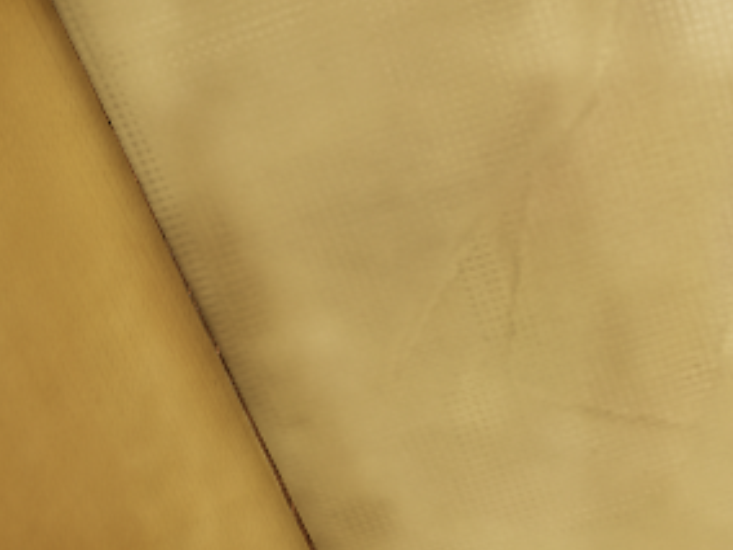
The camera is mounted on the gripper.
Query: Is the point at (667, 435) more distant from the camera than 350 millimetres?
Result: No.
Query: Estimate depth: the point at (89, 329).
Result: ~222 millimetres.
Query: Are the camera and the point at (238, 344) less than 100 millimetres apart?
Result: No.
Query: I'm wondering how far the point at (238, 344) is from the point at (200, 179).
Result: ~25 millimetres.
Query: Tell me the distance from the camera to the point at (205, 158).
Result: ~240 millimetres.
